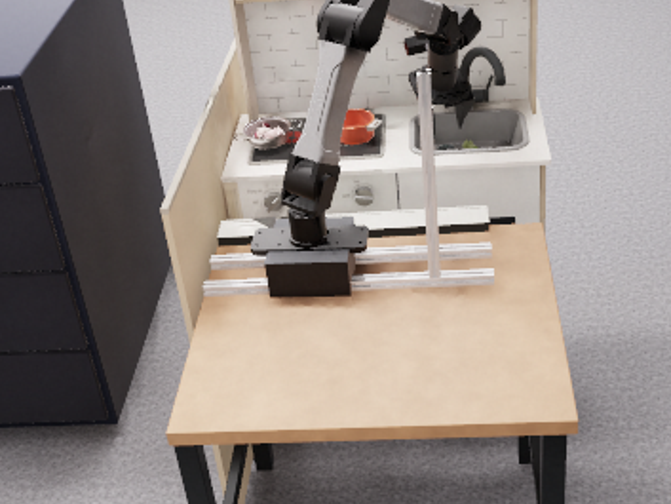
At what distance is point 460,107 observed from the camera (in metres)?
2.088

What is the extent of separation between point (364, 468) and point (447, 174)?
0.671 meters

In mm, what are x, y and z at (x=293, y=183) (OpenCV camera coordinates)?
(-70, -114, 1781)

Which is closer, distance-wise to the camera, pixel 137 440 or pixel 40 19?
pixel 40 19

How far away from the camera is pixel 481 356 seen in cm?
165.6

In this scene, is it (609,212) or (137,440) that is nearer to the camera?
(137,440)

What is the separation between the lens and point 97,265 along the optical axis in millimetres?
2334

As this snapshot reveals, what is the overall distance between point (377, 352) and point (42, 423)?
3.508ft

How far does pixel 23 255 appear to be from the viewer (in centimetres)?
215.6

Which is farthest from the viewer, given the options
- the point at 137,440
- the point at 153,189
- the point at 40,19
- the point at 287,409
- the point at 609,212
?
the point at 609,212

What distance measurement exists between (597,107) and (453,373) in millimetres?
2135

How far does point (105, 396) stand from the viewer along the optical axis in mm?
2377

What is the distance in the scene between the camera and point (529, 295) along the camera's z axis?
1.773 metres

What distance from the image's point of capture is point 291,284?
71.45 inches

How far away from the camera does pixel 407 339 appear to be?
1709mm

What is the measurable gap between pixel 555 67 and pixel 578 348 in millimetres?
1583

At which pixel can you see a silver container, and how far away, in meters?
[280, 139], 2.132 meters

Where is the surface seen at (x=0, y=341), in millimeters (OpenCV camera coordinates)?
(-712, 190, 2287)
